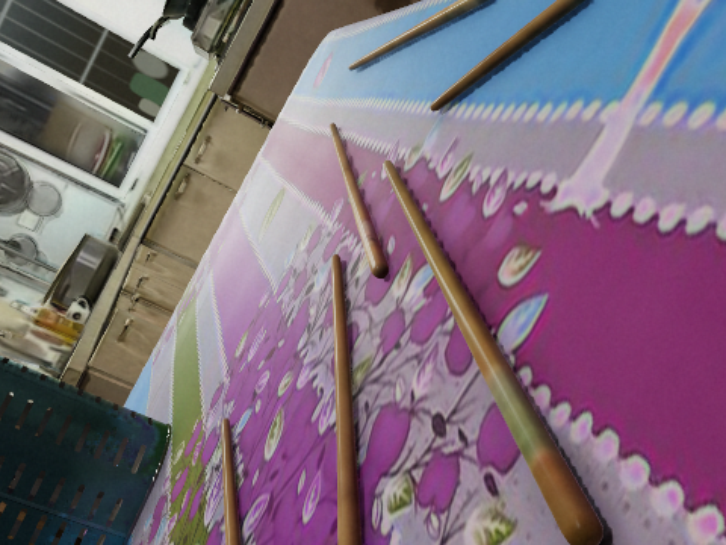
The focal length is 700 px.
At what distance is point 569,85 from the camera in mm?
216

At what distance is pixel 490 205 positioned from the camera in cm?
22.6

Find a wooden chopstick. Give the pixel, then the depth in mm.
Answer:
[516,400], 157 mm

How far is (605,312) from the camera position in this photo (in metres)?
0.15

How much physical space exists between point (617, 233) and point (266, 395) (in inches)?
8.79

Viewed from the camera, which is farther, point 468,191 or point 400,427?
point 468,191

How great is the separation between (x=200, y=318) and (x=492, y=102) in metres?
0.42

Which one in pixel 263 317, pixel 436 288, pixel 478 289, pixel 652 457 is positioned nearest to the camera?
pixel 652 457

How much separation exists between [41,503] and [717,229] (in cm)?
44.8

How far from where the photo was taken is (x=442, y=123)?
0.986 feet

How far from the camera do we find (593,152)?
18.7cm

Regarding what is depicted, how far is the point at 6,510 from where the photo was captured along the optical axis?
0.44 meters

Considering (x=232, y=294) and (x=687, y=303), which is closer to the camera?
(x=687, y=303)

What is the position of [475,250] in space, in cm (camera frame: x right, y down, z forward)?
(3.6, -0.7, 22.1)

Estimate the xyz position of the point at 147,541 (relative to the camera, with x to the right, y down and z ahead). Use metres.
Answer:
(-0.131, 0.163, 0.427)

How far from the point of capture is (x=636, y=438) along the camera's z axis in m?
0.13

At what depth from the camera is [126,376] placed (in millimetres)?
1898

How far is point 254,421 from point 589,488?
232 mm
